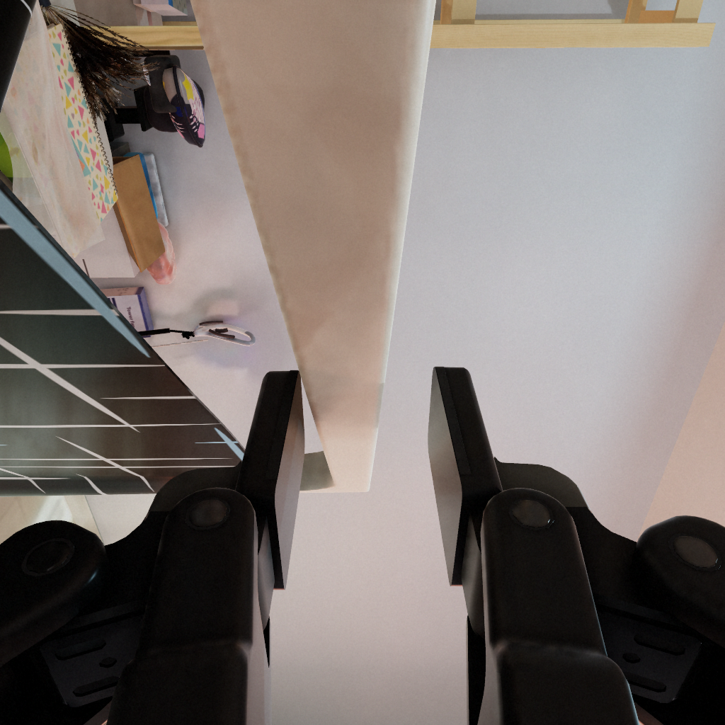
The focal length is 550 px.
From the look of it, the brown cardboard box at x=134, y=206 is 144.7 centimetres from the camera.
From the viewpoint of this photo, the feather duster at x=95, y=58 is 97.8 centimetres away.
Measured from the camera, point x=480, y=39 is 117.9 centimetres away.
